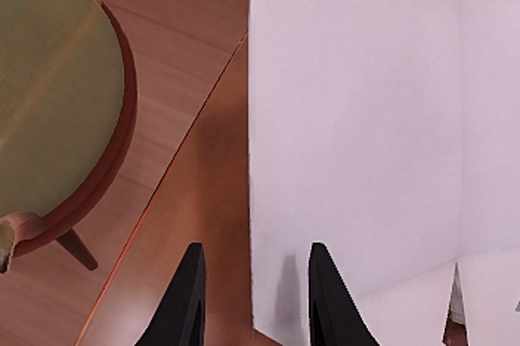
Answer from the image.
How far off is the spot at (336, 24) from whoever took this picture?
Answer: Maybe 14.9 cm.
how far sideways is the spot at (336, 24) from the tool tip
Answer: 2.8 cm right.
